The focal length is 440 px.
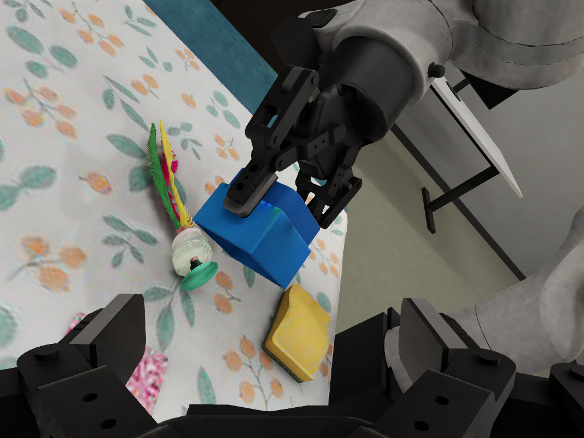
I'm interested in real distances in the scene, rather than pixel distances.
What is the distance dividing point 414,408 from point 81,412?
5.6cm

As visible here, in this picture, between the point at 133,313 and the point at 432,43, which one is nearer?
the point at 133,313

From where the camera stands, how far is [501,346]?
1.806ft

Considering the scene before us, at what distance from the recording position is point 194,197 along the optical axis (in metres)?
0.507

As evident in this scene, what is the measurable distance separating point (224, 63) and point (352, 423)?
0.744m

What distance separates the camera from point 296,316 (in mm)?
479

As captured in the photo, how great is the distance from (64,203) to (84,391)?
341mm

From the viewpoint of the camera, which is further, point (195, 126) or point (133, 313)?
point (195, 126)

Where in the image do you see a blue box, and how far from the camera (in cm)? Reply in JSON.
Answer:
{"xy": [270, 229], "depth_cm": 28.3}

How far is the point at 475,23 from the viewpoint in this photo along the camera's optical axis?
33.8 centimetres

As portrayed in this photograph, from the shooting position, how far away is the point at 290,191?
29.4 centimetres

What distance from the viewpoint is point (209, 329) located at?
0.422 m

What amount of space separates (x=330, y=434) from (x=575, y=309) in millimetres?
576

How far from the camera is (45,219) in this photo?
35.6 centimetres

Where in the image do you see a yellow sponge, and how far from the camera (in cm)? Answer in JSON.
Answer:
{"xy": [303, 327], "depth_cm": 47.8}

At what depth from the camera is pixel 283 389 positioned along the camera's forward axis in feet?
1.485

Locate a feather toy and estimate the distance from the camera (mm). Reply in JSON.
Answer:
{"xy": [184, 255], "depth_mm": 413}

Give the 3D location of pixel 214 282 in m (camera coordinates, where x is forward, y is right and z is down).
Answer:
(0.460, -0.081, 0.067)

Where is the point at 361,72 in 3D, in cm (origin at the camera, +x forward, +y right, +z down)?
(31.8, 5.1, -10.7)

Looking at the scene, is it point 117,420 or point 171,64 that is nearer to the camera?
point 117,420
